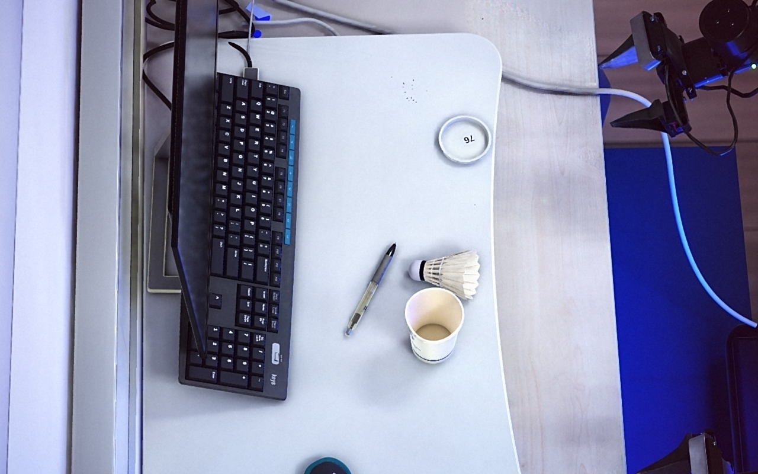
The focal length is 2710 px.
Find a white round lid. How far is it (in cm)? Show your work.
Pixel: (453, 139)
Edge pixels: (438, 139), (491, 139)
Span in the image = 491 - 438 = 53 px
True span ≈ 6.7 cm
Distance from the camera = focal length * true span / span in the image = 2710 * 6.7 / 53 = 342.6 cm
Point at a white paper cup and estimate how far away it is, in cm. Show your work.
Pixel: (436, 309)
Edge pixels: (409, 331), (463, 318)
Span in the image = sqrt((463 - 409)^2 + (331 - 318)^2) = 56 px
True span ≈ 6.7 cm
Distance from the camera = focal length * true span / span in the image = 2710 * 6.7 / 56 = 324.2 cm
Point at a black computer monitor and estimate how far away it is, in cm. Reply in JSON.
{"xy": [193, 147], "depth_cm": 312.3}
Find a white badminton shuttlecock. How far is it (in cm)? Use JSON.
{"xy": [455, 272], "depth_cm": 331.7}
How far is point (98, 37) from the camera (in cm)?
308.9
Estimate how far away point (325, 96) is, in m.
3.48
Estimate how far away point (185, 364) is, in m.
3.26
